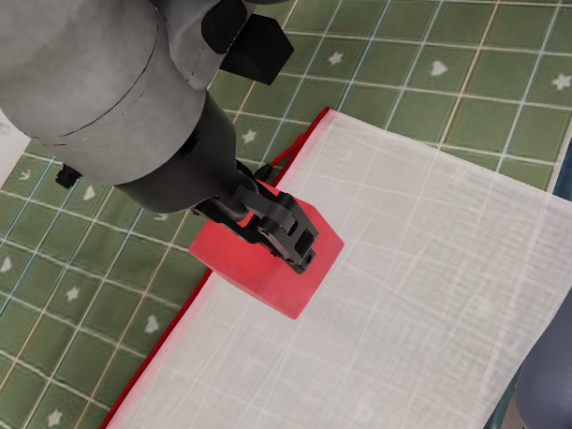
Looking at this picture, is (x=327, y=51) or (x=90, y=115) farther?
(x=327, y=51)

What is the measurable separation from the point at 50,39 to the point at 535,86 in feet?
1.274

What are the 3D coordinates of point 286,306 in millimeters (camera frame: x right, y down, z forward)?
(0, 65, 475)

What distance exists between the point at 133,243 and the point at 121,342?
0.094 m

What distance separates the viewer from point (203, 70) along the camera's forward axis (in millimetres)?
334

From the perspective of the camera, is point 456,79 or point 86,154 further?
point 456,79

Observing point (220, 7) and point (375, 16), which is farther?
point (375, 16)

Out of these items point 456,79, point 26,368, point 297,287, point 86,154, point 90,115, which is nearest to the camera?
point 90,115

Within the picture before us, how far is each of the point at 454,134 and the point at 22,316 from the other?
423 mm

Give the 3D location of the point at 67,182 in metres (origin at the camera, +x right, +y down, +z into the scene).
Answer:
(-0.110, -0.016, 0.337)

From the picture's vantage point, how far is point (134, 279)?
0.593 meters

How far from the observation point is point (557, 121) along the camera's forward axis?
1.644ft

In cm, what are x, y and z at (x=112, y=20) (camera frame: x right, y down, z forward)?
(-7.4, -8.3, 28.5)

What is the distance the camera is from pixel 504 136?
513 mm

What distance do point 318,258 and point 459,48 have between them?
22.9cm

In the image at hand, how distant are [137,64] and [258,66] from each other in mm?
77

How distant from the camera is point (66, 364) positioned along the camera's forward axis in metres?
0.579

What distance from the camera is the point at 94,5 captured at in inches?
10.73

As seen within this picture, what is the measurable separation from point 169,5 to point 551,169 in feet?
0.987

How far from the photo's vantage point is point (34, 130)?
0.994ft

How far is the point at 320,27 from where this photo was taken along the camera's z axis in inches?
25.45

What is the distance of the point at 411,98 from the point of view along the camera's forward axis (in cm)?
56.4

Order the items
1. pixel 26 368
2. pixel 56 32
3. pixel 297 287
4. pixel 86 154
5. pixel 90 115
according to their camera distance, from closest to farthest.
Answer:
pixel 56 32 → pixel 90 115 → pixel 86 154 → pixel 297 287 → pixel 26 368
